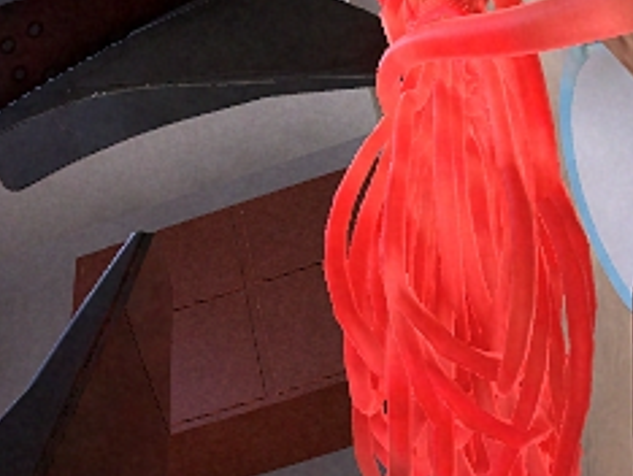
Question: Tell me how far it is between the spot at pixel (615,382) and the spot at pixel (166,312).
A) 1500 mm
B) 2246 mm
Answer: A

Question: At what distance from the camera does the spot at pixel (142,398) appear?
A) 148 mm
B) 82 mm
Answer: B

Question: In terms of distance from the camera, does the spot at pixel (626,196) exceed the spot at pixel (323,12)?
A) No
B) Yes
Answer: B

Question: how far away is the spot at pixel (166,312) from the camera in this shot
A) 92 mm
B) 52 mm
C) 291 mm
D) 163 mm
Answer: A

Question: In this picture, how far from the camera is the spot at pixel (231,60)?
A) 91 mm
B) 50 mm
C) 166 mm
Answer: C

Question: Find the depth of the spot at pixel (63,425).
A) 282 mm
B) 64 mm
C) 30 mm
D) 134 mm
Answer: B

